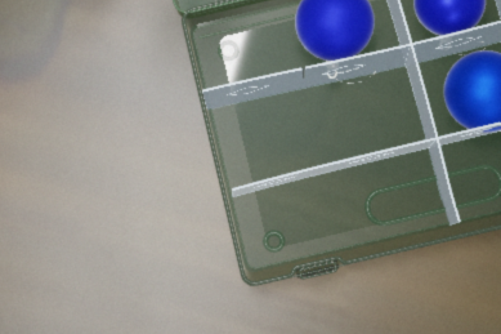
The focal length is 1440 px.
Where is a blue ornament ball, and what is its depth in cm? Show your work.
Position in the image: (345, 25)
Edge pixels: (296, 31), (373, 11)
Size in the image = sqrt((373 - 296)**2 + (31 - 11)**2) = 80 px
True size ~ 5.4 cm
Distance = focal length * true size / size in the image = 1440 * 5.4 / 80 = 97.2 cm
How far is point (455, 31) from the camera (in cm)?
100.1
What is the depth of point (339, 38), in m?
0.986
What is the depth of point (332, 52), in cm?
99.4
